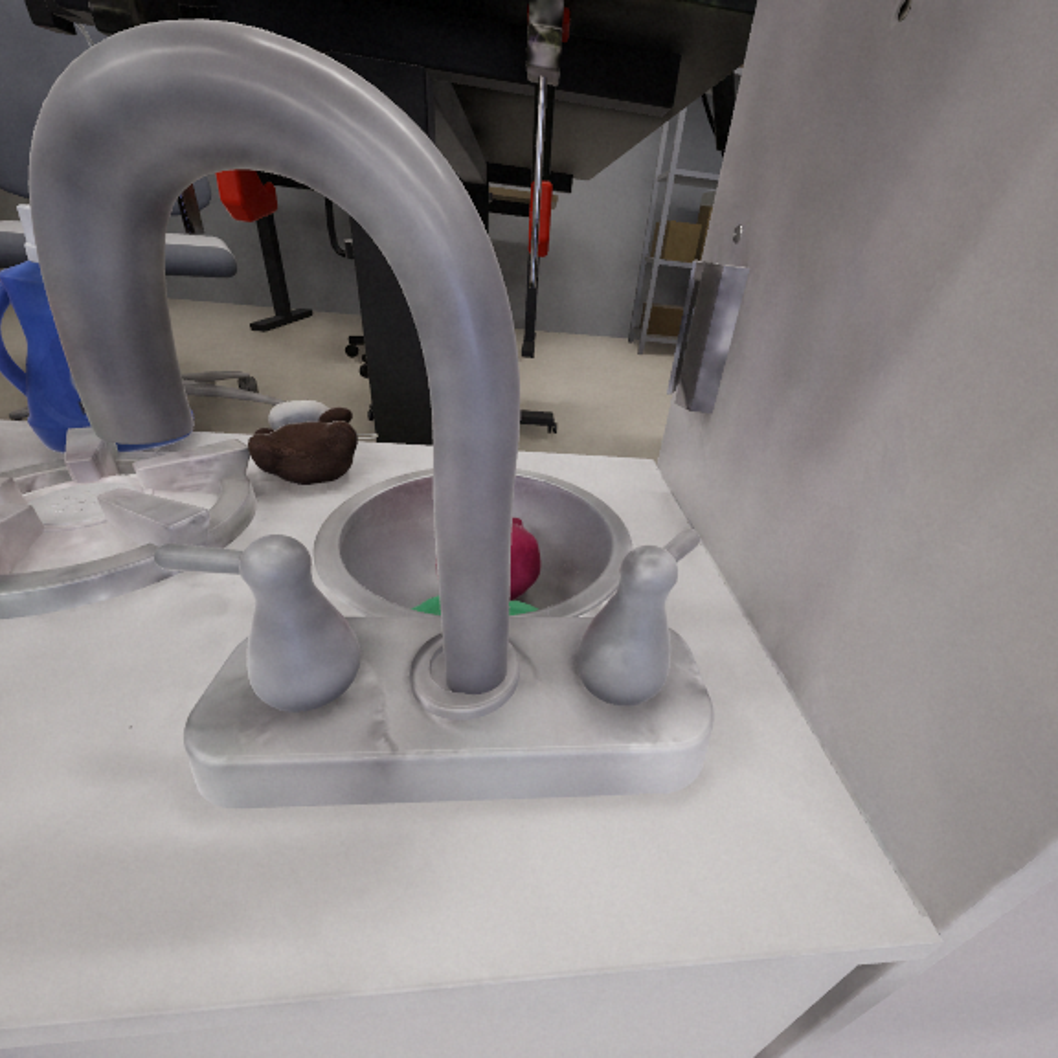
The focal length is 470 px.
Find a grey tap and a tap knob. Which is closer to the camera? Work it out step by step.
Grey tap: pixel (90, 243), depth ≈ 8.9 cm
Tap knob: pixel (605, 652), depth ≈ 14.1 cm
Depths: 8.9 < 14.1
Answer: grey tap
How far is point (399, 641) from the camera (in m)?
0.16
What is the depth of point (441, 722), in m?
0.14
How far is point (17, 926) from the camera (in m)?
0.10
